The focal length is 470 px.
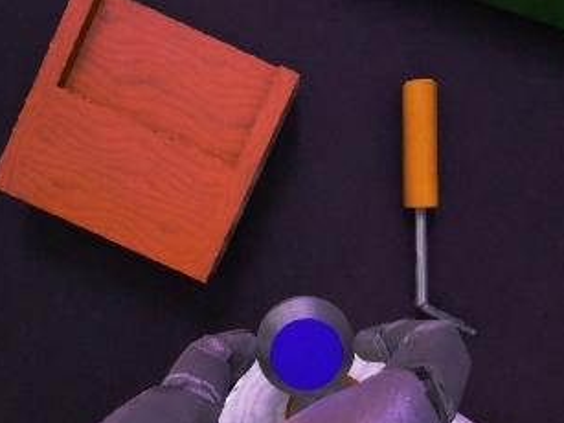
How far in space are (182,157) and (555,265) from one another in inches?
9.77

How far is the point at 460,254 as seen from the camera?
0.307m

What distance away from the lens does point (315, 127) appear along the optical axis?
0.999 ft

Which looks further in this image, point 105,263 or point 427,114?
point 105,263

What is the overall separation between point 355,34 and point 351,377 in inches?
8.30

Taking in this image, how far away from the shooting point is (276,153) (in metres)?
0.305

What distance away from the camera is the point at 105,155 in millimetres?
261

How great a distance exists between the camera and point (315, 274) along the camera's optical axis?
12.12 inches

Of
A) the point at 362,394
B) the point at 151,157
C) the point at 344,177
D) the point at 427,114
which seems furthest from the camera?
the point at 344,177

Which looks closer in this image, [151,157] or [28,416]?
[151,157]

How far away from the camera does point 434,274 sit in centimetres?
30.8

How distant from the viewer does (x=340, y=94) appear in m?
0.304

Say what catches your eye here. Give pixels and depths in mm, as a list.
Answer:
- case (203, 116): 268 mm
- blue tejo (320, 348): 198 mm

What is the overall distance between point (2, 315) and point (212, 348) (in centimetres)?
20.5

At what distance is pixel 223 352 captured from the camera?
0.592 ft

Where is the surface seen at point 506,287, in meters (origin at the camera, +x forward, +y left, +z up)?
(0.308, -0.147, -0.050)

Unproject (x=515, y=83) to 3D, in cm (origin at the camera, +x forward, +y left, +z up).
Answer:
(30.3, -15.1, 8.2)

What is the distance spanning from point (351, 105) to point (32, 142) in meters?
0.191
